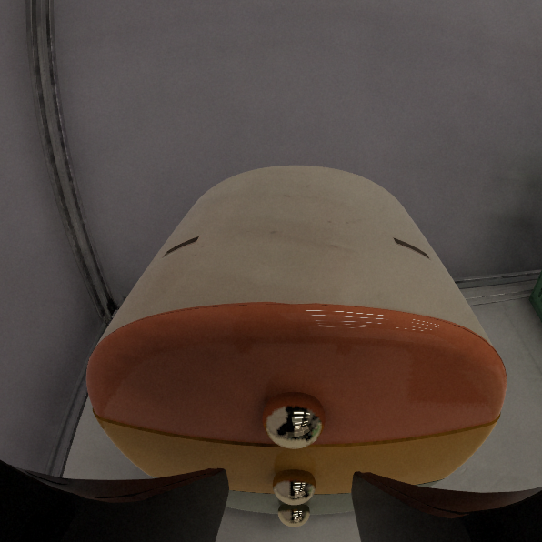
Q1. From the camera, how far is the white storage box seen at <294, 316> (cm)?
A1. It's about 10.1 cm away.

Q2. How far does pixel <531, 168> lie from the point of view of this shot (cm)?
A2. Somewhere near 40.9 cm.

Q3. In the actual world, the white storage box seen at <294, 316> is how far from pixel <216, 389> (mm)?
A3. approx 46 mm

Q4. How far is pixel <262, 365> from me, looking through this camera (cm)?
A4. I'd estimate 10.9 cm.

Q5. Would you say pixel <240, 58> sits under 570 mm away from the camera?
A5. Yes.

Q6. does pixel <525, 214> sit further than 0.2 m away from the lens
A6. Yes.

